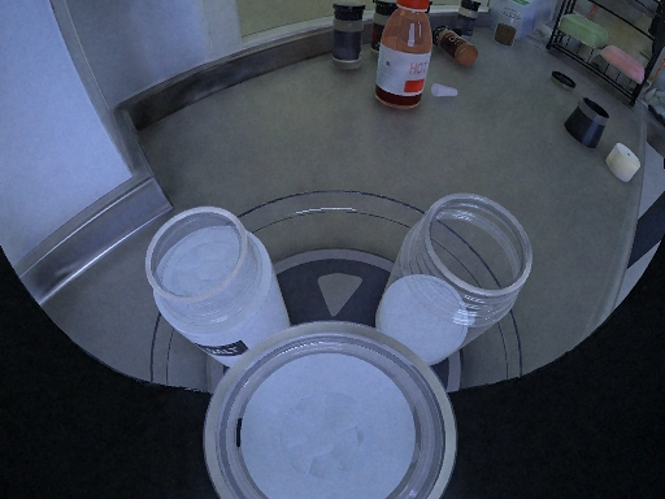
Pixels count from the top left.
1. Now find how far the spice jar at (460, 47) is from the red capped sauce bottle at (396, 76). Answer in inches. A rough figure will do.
About 9 inches
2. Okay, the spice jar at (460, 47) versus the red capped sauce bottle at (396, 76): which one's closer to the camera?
The red capped sauce bottle
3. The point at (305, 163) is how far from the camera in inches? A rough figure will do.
About 11 inches
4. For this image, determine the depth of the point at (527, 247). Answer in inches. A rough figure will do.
About 4 inches
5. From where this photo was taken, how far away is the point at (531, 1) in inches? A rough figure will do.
About 20 inches
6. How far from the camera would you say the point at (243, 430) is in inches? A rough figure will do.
About 3 inches
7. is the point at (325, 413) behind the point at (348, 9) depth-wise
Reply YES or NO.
NO
